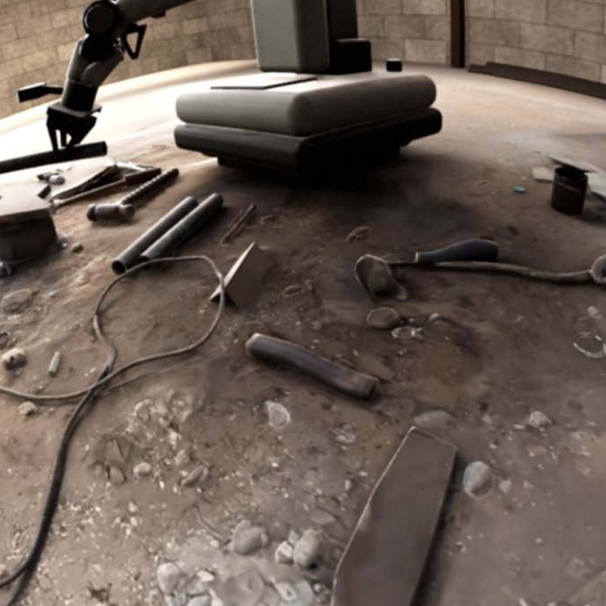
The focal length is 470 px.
d(the dark rod located at column 281, row 350, the angle iron offcut located at column 257, row 262):
0.216 m
d(the torn white sheet located at column 597, row 177, the flat bar located at column 417, row 471):
0.952 m
d(the dark metal pipe located at column 29, row 160, point column 129, row 25):
0.365 m
d(point column 567, row 298, point column 296, row 50):
0.736 m
